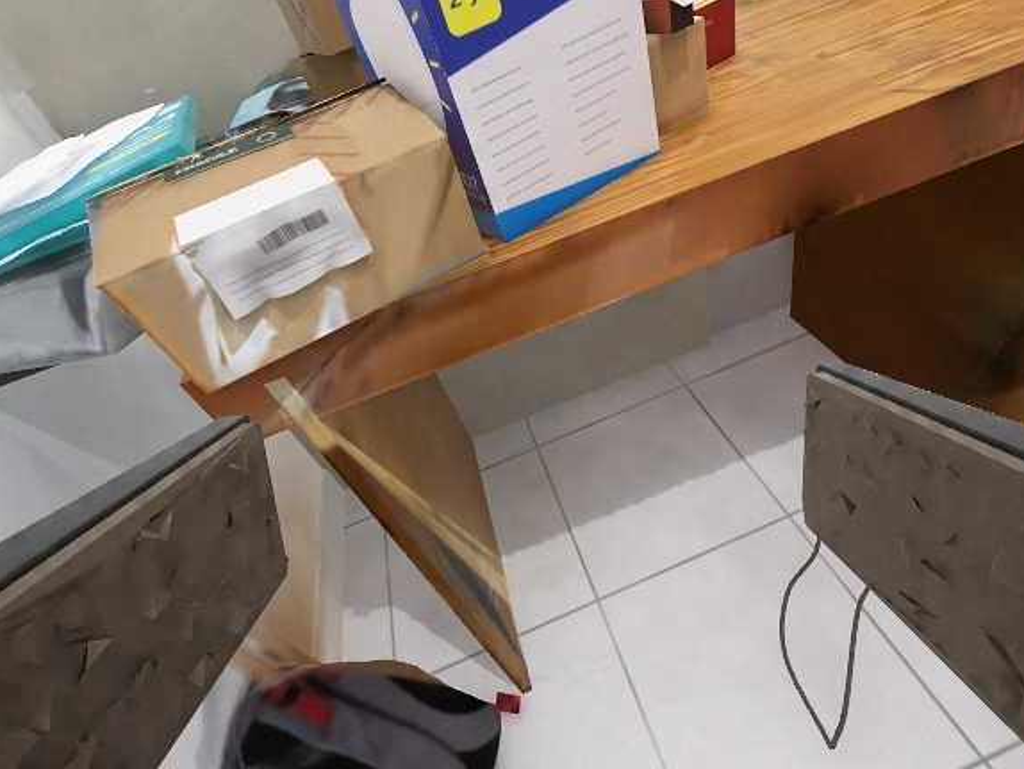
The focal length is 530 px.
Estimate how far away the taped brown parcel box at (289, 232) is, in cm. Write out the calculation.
Actual size ≈ 23.5 cm
Endpoints: (119, 308), (454, 160)
Size in the image = √((454 - 119)² + (308 - 160)²) = 366 px
Depth = focal length · actual size / size in the image = 530 · 23.5 / 366 = 34.0 cm
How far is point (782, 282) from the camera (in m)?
1.402
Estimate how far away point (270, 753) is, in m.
0.692
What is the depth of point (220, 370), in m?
0.385
